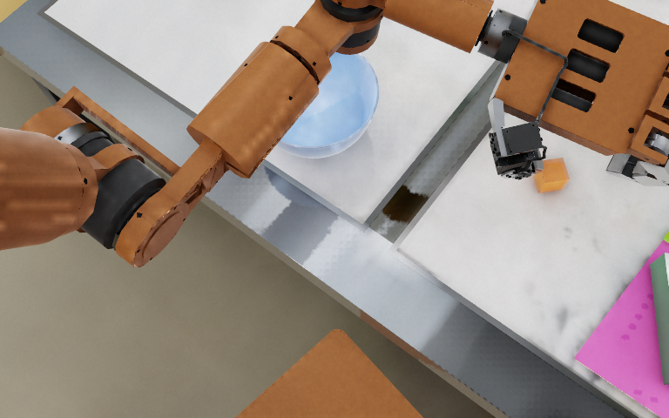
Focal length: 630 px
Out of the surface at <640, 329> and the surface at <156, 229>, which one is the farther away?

the surface at <640, 329>

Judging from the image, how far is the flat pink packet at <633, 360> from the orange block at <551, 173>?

roughly 216 millimetres

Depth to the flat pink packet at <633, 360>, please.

roughly 655 millimetres

